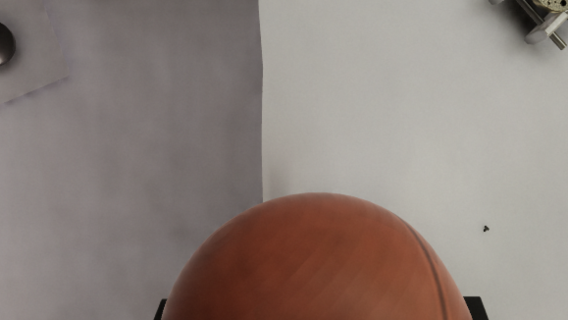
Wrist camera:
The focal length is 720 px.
Depth reading at point [439, 133], in metres? Answer in a sentence.
=> Point [439, 133] has a depth from the camera of 0.205m.
Report the depth value at point [432, 297]. [metres] Answer in a sentence.
=> The depth of point [432, 297] is 0.124m.
How far is point [214, 295] from where the picture was taken, in metres? Answer in a sentence.
=> The depth of point [214, 295] is 0.123m.
Camera-to-point [200, 21] range, in metres? Answer in a sentence.
=> Point [200, 21] sits 0.379m from the camera.
At what distance from the camera does point [539, 116] appear, in metres? Answer in a sentence.
=> From the look of it, point [539, 116] is 0.209m from the camera.
